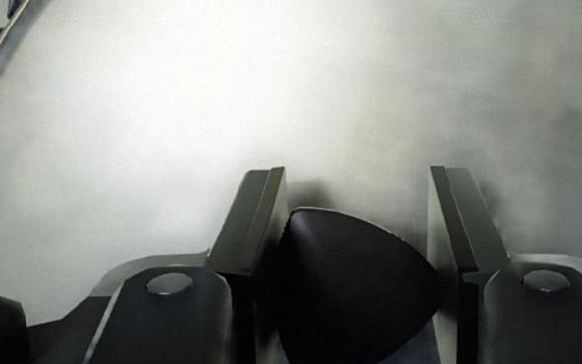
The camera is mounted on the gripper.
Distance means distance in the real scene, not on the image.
[request] Point 379,93 to point 534,343, how far?
[reply] About 3.1 inches
[request] Range to point 385,50?
[reply] About 5.2 inches
[request] How far away from the viewer does point 282,197 sit?
[reply] About 4.4 inches
[request] please estimate depth for point 379,93
[reply] About 5.2 inches
[request] Find which of point 534,343 and point 109,228 lies farther from the camera.
[reply] Point 109,228
[request] From the camera's point of view, which is nearer: point 201,161 or point 254,229?
[reply] Point 254,229
[request] how far apart point 109,228 and point 254,229
[reply] About 2.2 inches
